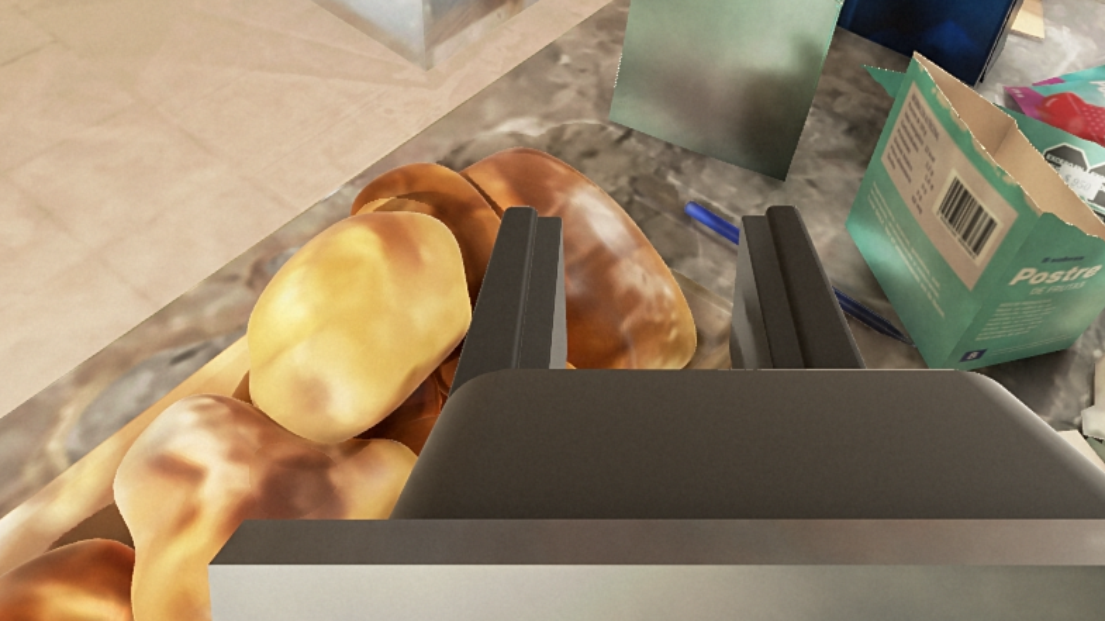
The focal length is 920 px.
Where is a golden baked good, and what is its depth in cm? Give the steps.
Location: (376, 275)
Edge pixels: (264, 412), (448, 228)
Size in pixels = √((448 − 264)² + (412 − 228)²) = 260 px
Actual size ≈ 10.0 cm
Depth = focal length × actual size ÷ size in pixels = 920 × 10.0 ÷ 260 = 35.4 cm
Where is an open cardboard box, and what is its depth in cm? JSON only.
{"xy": [977, 292], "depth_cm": 41.9}
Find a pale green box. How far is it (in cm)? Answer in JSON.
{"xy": [763, 58], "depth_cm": 48.4}
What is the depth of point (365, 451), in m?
0.33
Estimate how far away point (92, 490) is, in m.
0.37
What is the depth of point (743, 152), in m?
0.54
